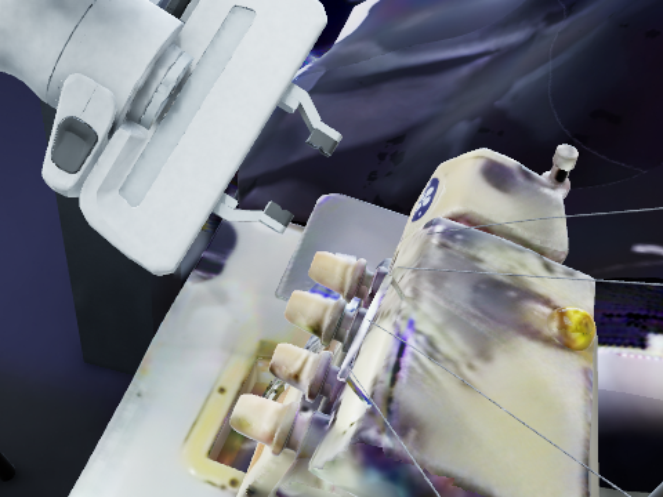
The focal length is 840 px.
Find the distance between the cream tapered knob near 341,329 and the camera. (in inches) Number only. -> 18.5
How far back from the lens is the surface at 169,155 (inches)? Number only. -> 20.4
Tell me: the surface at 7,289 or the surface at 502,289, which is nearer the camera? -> surface at 502,289
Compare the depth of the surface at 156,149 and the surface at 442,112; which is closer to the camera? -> surface at 156,149
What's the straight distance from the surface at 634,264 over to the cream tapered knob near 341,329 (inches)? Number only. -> 11.4
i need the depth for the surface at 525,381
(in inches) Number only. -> 16.7
